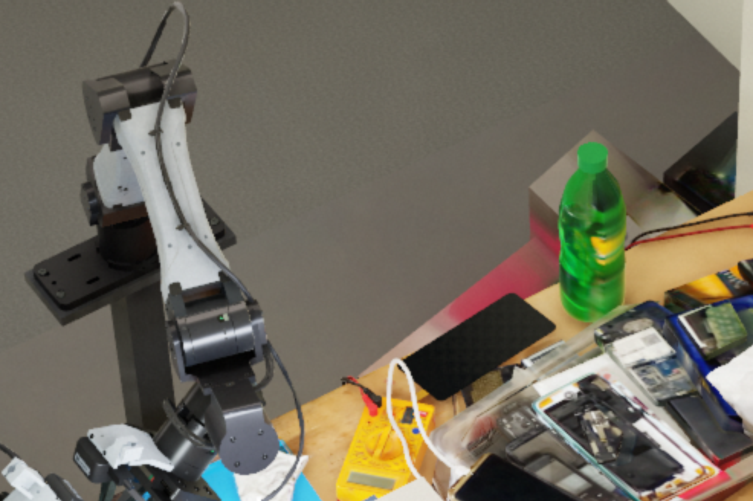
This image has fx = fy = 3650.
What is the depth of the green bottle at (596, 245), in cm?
365.0
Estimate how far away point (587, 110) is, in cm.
500.4
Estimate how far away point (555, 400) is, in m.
3.59
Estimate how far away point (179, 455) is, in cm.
337.8
